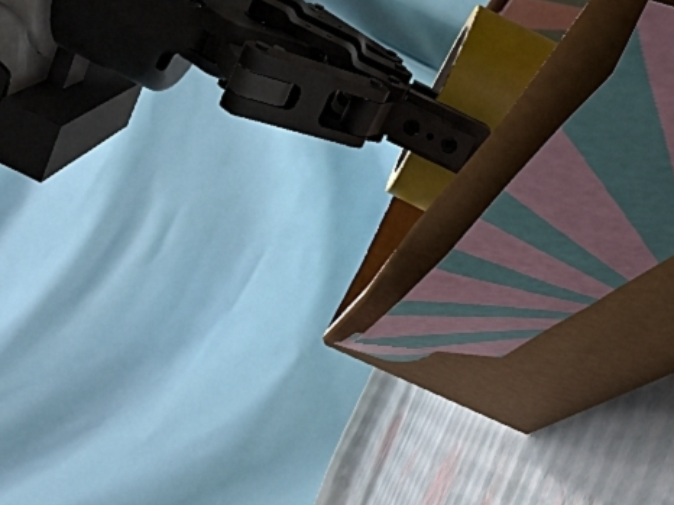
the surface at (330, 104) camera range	34.8 cm
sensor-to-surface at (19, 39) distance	33.9 cm
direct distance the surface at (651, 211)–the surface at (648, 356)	9.7 cm
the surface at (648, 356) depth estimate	30.5 cm
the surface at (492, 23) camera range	37.0 cm
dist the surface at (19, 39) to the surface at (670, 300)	24.8 cm
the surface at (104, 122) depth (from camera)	39.4 cm
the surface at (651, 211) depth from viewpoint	22.2 cm
